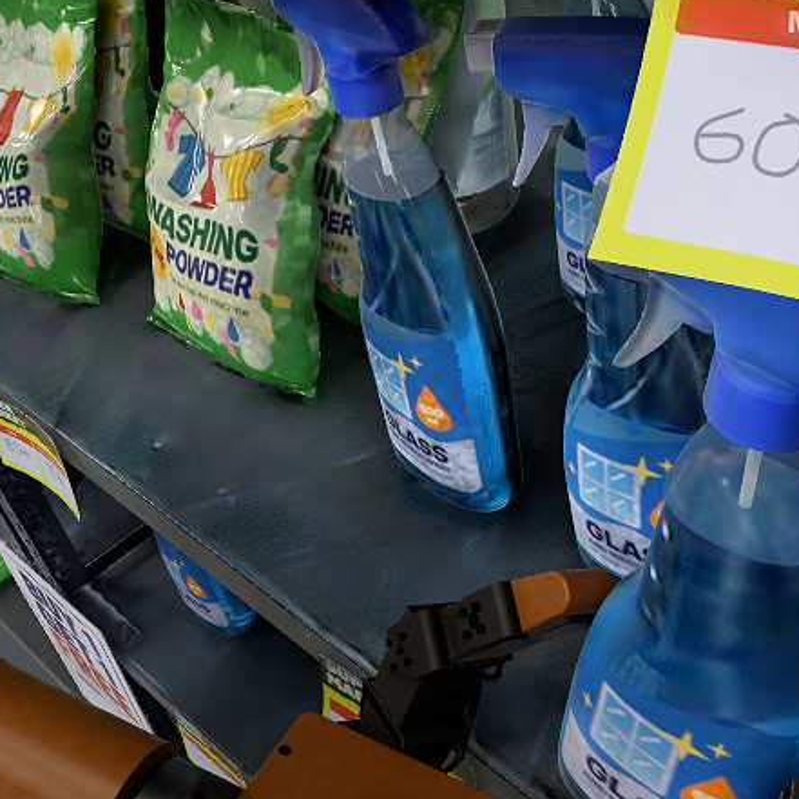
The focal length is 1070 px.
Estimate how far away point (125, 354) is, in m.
0.732
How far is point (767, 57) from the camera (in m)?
0.164
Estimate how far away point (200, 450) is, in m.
0.647
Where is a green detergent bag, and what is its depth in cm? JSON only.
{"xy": [2, 189], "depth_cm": 75.1}
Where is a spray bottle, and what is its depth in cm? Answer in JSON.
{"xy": [658, 665], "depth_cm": 33.2}
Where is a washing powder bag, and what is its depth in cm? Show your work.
Pixel: (212, 136)
Edges: (226, 363), (248, 9)
Apparent span = √((248 − 226)² + (363 − 9)²) = 355 px
Real span ≈ 21.1 cm
Distance = focal length × real span / apparent span = 1070 × 21.1 / 355 = 63.6 cm
